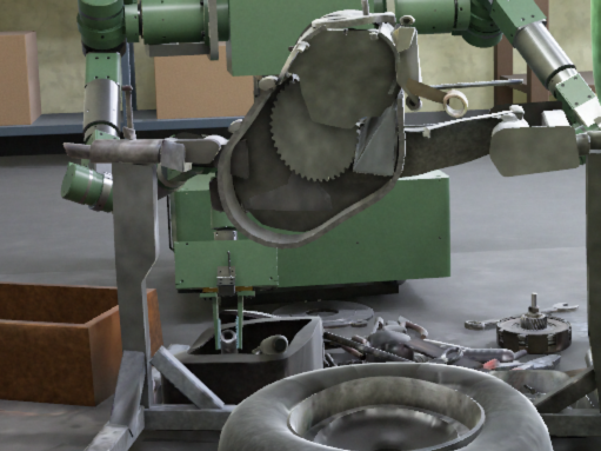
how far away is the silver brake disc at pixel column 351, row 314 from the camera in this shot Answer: 2.49 metres.
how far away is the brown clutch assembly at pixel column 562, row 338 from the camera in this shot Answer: 2.23 metres.
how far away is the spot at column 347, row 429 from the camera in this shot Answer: 1.66 metres.
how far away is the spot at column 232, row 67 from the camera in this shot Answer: 2.50 metres.
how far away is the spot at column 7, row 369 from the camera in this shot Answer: 2.07 metres.
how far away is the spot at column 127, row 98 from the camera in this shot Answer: 1.77 metres.
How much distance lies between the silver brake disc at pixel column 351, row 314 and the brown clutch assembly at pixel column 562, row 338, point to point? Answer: 0.43 metres.
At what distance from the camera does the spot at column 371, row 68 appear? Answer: 1.66 metres.
